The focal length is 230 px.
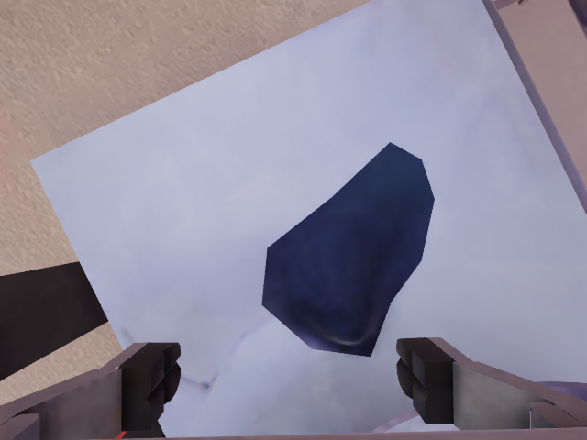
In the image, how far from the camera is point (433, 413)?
2.61 inches

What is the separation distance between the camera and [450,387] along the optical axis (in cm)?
6.6

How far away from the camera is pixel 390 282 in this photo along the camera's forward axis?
0.725 feet

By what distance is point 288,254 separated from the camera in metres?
0.224

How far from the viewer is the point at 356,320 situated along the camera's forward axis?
0.621 ft

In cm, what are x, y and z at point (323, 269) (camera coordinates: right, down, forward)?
(2.7, 4.5, 20.8)

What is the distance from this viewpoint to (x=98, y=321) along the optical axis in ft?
1.524

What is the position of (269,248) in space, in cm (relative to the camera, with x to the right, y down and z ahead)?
(-2.4, 2.8, 22.4)

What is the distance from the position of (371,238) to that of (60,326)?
1.758ft

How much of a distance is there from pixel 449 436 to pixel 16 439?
7.6 centimetres

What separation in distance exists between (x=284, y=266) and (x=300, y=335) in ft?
0.230

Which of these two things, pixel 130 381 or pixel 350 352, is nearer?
pixel 130 381

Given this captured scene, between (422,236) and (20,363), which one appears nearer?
(422,236)

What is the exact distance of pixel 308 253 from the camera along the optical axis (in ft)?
0.715

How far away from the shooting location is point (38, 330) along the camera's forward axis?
0.363m

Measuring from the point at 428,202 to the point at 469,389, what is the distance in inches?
7.79

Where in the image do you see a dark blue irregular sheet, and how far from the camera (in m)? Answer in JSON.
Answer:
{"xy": [384, 234], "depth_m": 0.221}

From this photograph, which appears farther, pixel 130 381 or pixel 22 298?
pixel 22 298
